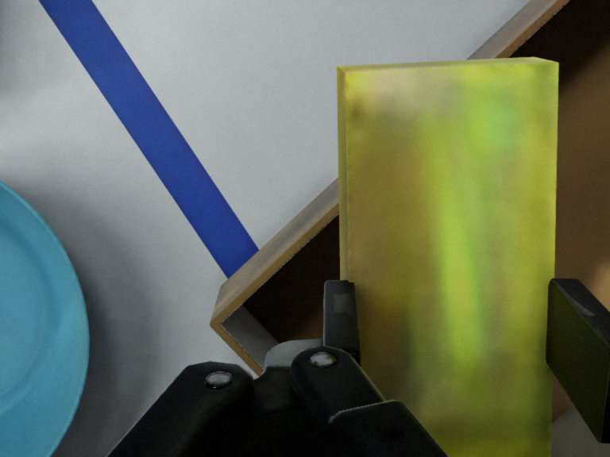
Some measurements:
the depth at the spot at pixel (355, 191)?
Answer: approximately 0.161 metres
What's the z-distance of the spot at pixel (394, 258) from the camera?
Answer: approximately 0.164 metres
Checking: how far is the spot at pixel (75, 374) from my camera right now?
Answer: approximately 0.317 metres
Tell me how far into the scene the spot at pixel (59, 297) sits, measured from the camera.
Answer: approximately 0.348 metres
